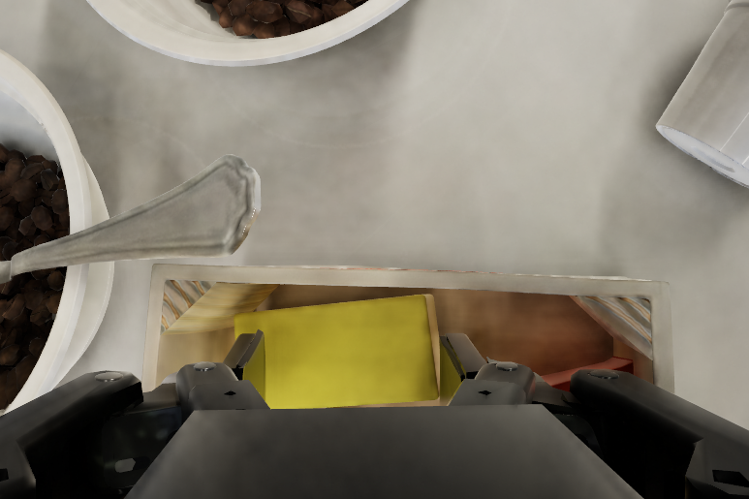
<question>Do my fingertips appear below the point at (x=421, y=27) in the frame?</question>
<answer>Yes.</answer>
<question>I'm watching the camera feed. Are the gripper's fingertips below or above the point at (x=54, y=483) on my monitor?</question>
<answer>The gripper's fingertips appear above the point at (x=54, y=483) in the shot.</answer>
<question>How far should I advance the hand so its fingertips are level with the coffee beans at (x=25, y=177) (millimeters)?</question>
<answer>66 millimeters along the approach axis.</answer>
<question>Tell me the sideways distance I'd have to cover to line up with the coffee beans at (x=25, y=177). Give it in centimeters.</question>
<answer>Maybe 12.5 centimeters left.</answer>
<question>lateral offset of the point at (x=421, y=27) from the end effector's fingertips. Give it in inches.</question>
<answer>For the point at (x=421, y=27): 1.0 inches right.</answer>
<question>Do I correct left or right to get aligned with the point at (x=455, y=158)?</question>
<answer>Right for the point at (x=455, y=158).</answer>
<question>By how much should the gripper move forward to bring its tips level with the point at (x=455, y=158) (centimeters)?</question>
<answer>Around 4.2 centimeters forward.</answer>
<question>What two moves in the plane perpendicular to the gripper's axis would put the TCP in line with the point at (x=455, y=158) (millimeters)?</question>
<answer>The gripper should go 36 millimeters right and 61 millimeters up.</answer>
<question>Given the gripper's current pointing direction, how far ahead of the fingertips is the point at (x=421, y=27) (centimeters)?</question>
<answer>5.4 centimeters more.</answer>
